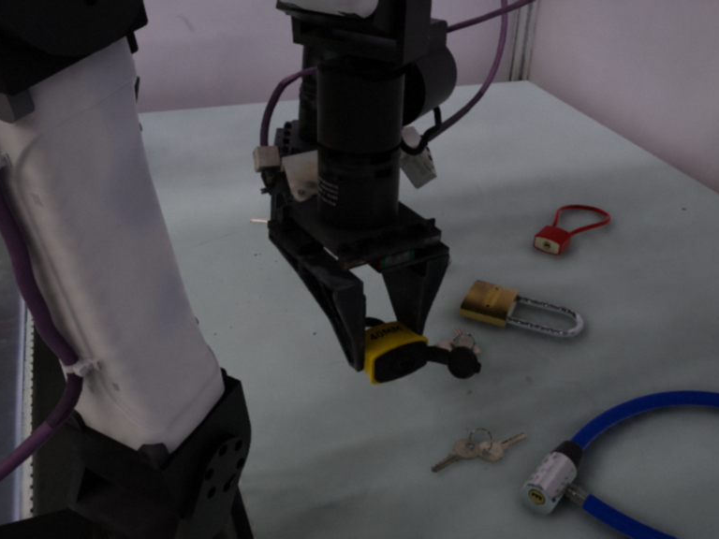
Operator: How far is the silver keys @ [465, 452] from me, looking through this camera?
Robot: 560 mm
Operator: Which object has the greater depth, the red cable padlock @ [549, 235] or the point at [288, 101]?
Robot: the point at [288, 101]
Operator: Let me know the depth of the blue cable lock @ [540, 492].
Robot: 504 mm
